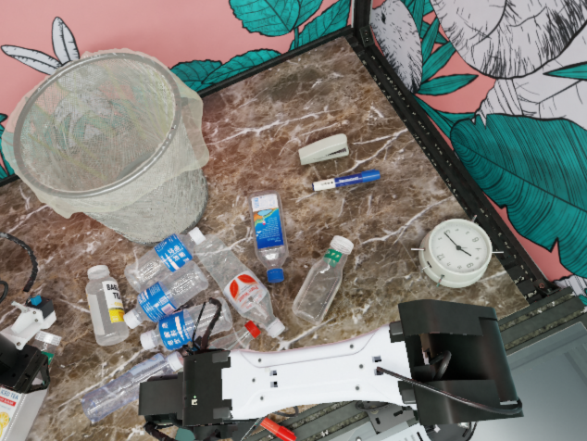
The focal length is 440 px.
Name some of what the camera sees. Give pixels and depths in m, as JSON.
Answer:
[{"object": "clear bluish plastic bottle", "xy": [99, 407], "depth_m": 0.729}, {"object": "clear plastic container", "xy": [318, 283], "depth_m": 0.776}, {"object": "bin", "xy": [103, 218], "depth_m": 0.726}]

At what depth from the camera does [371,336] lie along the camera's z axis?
1.195 ft

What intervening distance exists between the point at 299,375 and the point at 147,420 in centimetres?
23.4

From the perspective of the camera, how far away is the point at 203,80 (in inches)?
41.22

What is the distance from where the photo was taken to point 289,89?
1.02 metres

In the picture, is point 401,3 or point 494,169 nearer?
point 494,169

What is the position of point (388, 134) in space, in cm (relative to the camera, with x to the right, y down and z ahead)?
(19.8, -17.9, 94.7)

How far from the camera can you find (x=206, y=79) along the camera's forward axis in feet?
3.44

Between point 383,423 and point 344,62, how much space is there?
760 millimetres

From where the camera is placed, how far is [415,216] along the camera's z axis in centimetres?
86.9

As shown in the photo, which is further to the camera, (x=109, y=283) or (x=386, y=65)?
(x=386, y=65)

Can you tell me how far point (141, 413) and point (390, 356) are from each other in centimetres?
29.9

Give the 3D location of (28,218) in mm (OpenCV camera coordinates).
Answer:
(-585, -5, 947)

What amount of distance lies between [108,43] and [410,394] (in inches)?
33.47

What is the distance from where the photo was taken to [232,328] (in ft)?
2.67

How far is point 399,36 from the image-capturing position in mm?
981

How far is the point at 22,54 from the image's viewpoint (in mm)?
808

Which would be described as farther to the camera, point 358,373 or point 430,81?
point 430,81
